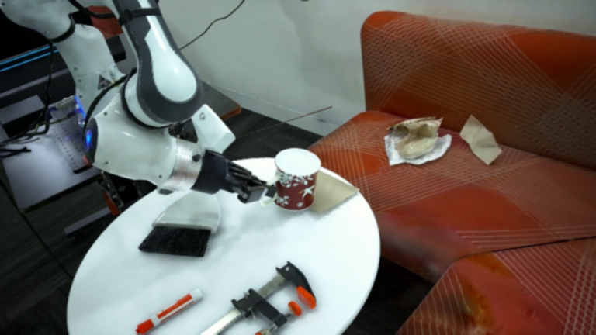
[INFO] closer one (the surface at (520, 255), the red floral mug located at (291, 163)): the red floral mug located at (291, 163)
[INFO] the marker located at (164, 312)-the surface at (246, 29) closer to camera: the marker located at (164, 312)
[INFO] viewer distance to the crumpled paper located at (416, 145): 152.4 cm
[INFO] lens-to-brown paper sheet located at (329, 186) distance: 102.9 cm
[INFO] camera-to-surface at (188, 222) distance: 97.8 cm
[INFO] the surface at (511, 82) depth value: 139.6 cm
